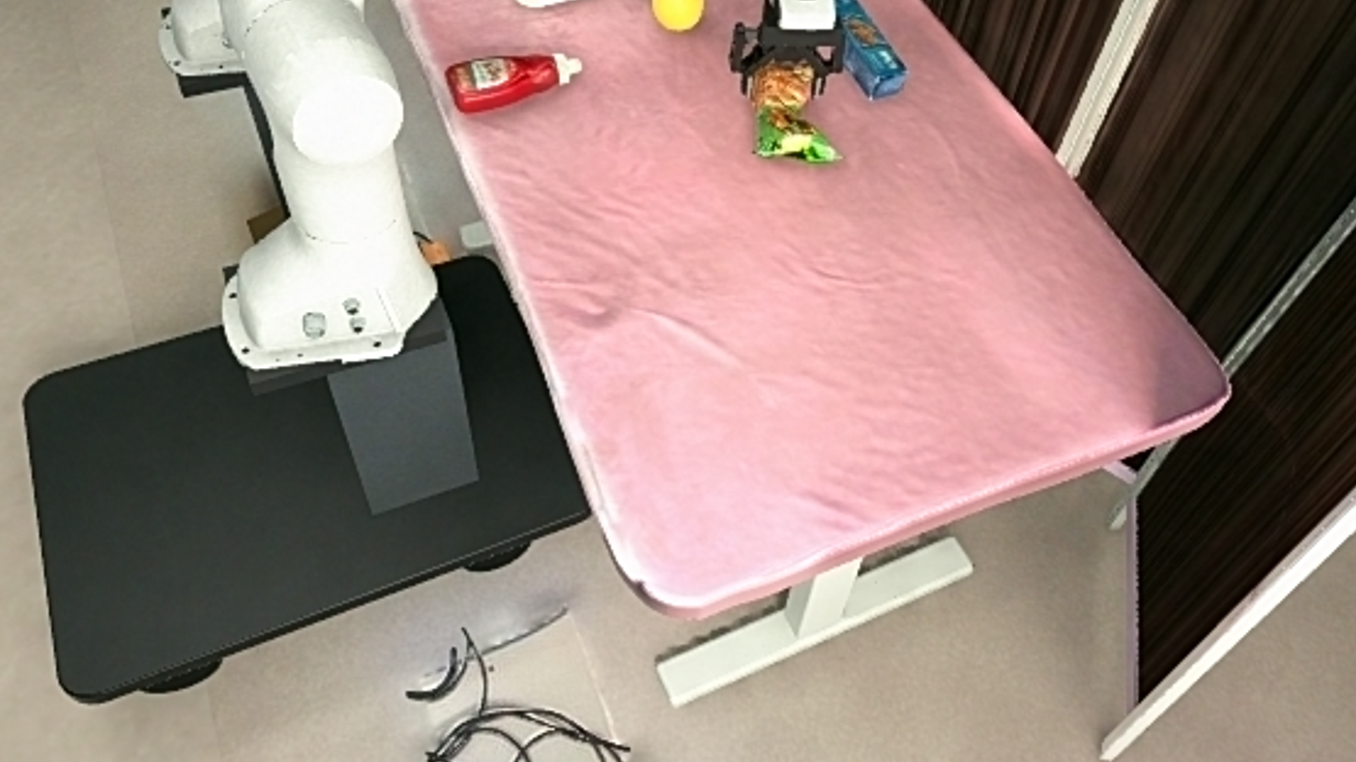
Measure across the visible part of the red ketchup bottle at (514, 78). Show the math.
Actual size ~ 14.5 cm
Endpoints: (450, 91), (559, 69)
Size in pixels = sqrt((559 - 450)**2 + (91 - 69)**2) = 111 px
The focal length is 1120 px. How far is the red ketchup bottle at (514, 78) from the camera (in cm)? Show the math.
Depth = focal length * actual size / size in pixels = 1120 * 14.5 / 111 = 146.3 cm
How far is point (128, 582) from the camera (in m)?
1.60
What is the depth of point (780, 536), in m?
1.11
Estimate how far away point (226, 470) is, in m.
1.72
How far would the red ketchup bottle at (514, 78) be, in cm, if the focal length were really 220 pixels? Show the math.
Depth = focal length * actual size / size in pixels = 220 * 14.5 / 111 = 28.7 cm
